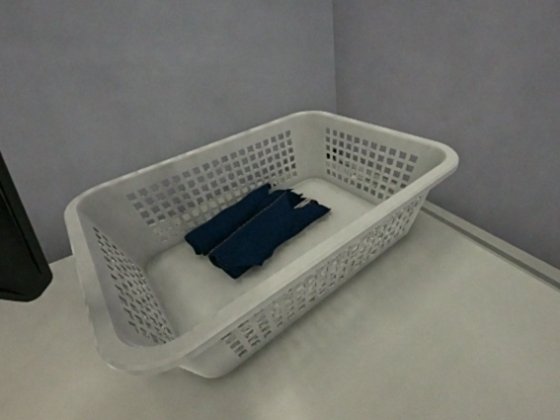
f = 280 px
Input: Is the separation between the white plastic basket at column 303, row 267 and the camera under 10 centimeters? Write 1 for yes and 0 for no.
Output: 0
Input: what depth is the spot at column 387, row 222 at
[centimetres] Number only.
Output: 27.3
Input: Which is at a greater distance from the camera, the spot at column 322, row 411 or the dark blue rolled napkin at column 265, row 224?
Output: dark blue rolled napkin at column 265, row 224
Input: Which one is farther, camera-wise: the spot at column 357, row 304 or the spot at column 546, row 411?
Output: spot at column 357, row 304
